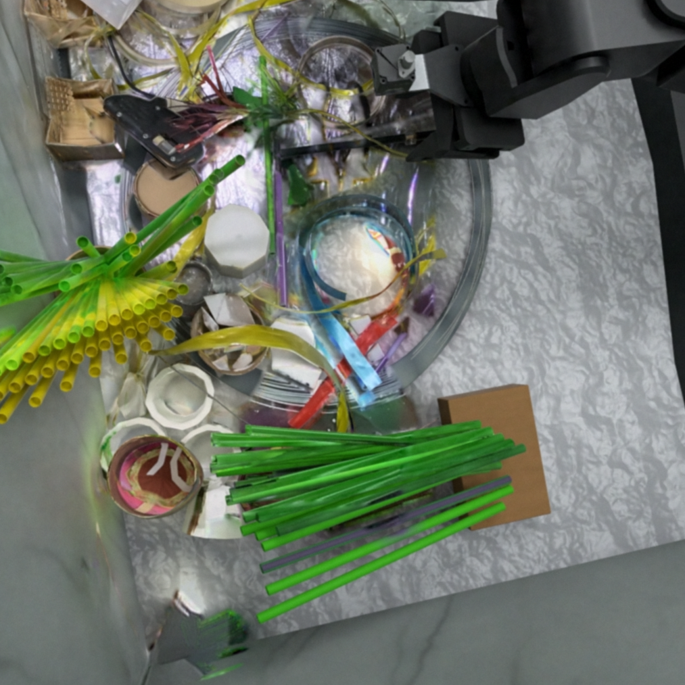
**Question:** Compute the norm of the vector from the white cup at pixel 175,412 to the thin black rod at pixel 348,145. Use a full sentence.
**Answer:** As the crow flies, the white cup at pixel 175,412 to the thin black rod at pixel 348,145 is 293 millimetres.

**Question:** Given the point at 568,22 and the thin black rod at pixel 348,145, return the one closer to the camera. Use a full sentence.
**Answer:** Comparing how far the point at 568,22 and the thin black rod at pixel 348,145 are from the camera, the nearer is the point at 568,22.

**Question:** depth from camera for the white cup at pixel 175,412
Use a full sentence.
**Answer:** The distance between the lens and the white cup at pixel 175,412 is 601 millimetres.

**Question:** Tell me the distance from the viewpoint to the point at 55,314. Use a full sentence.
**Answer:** The distance between the lens and the point at 55,314 is 410 millimetres.

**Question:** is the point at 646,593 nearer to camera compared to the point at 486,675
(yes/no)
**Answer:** No

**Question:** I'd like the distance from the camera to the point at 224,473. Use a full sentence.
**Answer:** The camera sees the point at 224,473 at a depth of 511 millimetres.

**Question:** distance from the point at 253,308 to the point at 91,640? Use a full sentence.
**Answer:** A straight line from the point at 253,308 to the point at 91,640 would be 297 millimetres long.

